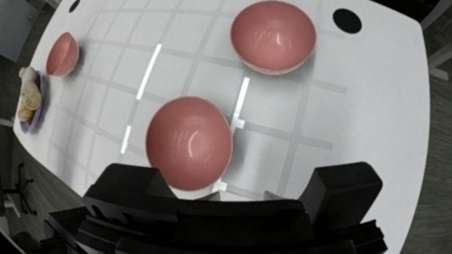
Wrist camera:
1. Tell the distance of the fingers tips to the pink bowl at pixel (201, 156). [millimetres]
Approximately 132 millimetres
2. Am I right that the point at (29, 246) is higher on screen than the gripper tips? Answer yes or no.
No
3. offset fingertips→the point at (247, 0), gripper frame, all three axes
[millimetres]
Right: 12 millimetres, up: 176 millimetres, forward: 274 millimetres
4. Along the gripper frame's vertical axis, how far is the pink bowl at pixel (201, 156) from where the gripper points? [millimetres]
Down: 46 millimetres
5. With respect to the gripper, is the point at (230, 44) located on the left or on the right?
Left
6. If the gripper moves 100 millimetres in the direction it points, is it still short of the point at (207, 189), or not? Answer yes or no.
No
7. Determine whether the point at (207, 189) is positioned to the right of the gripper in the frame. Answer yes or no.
No
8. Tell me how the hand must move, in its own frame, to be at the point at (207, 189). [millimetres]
Left: 51 millimetres, down: 87 millimetres, forward: 81 millimetres
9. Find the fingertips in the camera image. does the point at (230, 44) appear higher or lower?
Higher
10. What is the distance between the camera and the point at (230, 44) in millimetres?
Approximately 310 millimetres
